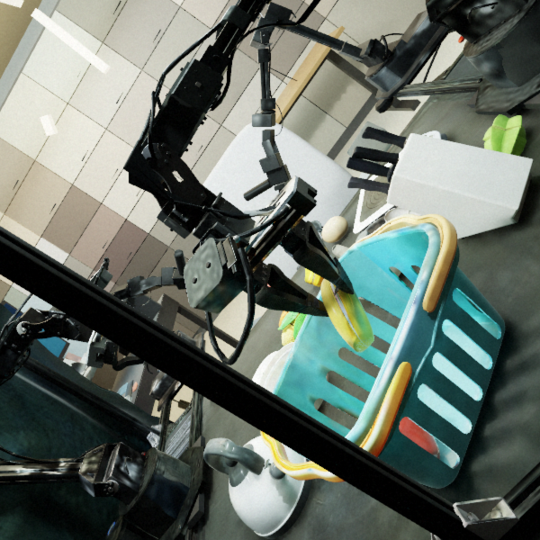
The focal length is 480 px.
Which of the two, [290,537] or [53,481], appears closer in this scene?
[290,537]

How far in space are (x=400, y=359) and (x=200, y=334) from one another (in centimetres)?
105.4

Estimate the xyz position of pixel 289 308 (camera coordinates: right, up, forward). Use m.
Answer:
(0.016, -0.036, 0.488)

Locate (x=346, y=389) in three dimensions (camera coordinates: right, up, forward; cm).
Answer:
(9.9, -15.8, 68.3)

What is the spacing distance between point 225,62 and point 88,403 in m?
0.959

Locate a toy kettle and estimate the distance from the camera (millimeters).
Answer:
(278, 509), 608 millimeters

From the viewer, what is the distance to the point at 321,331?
1.896 ft

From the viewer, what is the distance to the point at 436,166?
591 mm

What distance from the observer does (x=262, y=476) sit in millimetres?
617

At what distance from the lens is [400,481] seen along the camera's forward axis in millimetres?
368

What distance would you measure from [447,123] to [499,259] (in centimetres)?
39.4

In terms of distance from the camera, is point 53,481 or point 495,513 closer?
point 495,513

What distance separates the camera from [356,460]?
35.2 centimetres

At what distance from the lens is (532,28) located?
0.637 m

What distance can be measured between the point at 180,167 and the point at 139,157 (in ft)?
0.130

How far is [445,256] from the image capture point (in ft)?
1.436

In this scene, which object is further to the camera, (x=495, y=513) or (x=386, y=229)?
(x=386, y=229)

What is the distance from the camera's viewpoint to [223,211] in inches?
16.85
